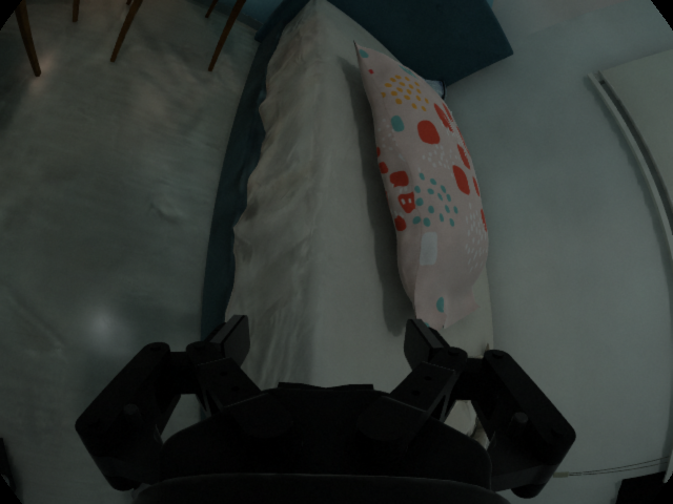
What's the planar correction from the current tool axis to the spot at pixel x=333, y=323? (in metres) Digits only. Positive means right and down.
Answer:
(0.006, 0.094)
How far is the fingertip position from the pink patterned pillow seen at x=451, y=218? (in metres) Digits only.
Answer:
0.381
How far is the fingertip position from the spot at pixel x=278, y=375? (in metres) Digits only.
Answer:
0.266
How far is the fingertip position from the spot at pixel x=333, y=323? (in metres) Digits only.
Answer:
0.246
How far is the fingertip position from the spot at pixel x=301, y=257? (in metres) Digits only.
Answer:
0.264
